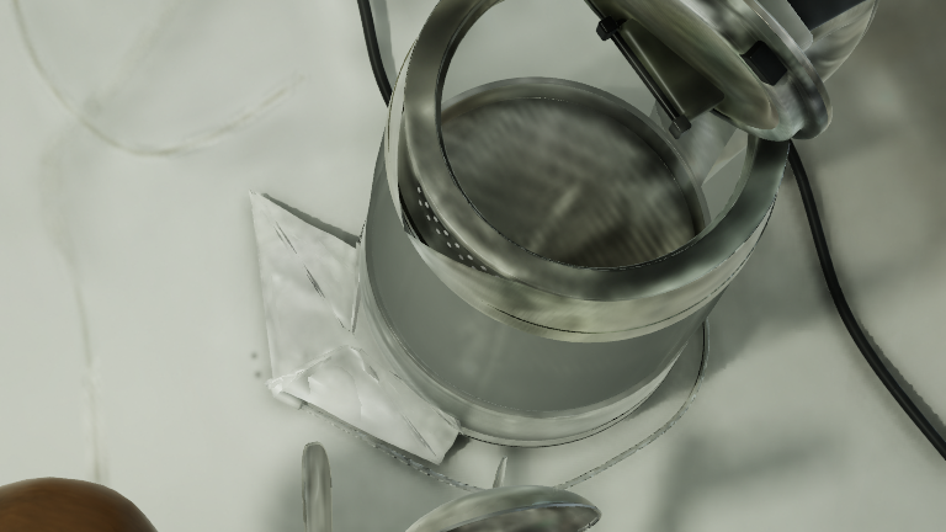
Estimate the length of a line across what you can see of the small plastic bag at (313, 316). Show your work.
True size ≈ 12.4 cm
Edge pixels: (251, 205), (383, 440)
Size in the image = √((383 - 251)² + (440 - 205)²) = 270 px
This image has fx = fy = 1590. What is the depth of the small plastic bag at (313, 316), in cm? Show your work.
Distance = focal length × true size / size in the image = 1590 × 12.4 / 270 = 73.0 cm
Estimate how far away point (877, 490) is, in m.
0.722
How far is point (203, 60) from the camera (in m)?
0.749
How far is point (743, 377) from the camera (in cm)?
73.0
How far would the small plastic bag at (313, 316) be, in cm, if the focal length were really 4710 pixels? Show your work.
Distance = focal length × true size / size in the image = 4710 × 12.4 / 270 = 216.3 cm
